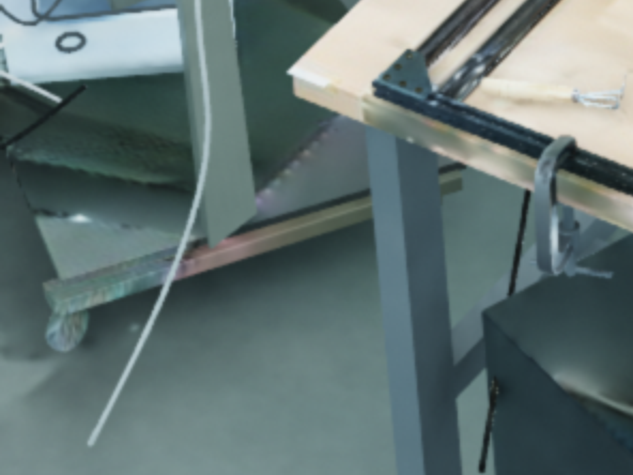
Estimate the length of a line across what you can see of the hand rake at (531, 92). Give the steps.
Physical size ~ 15.4 cm
Edges: (481, 90), (624, 96)
Size in pixels = sqrt((624 - 481)**2 + (96 - 90)**2) = 143 px
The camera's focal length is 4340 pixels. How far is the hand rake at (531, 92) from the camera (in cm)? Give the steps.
Distance = focal length * physical size / size in pixels = 4340 * 15.4 / 143 = 467.4 cm
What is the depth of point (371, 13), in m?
4.61
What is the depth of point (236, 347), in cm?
545.8
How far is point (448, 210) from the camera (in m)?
5.65
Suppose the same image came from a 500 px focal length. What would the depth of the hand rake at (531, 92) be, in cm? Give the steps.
Distance = focal length * physical size / size in pixels = 500 * 15.4 / 143 = 53.8 cm
